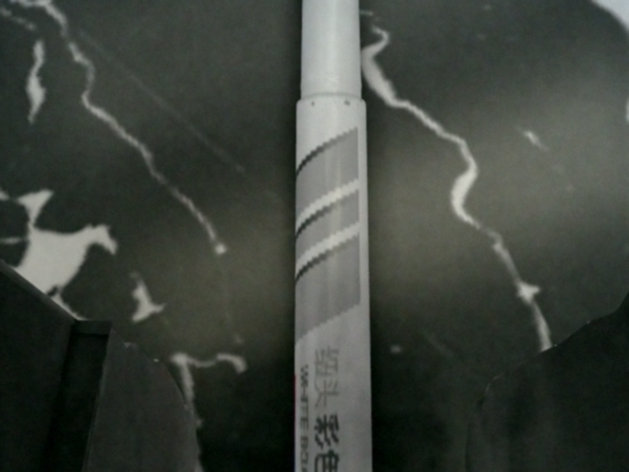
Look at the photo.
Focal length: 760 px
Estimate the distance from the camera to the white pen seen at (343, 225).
0.100 meters
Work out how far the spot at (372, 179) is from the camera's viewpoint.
0.111 meters
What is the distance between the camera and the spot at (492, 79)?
0.113 meters
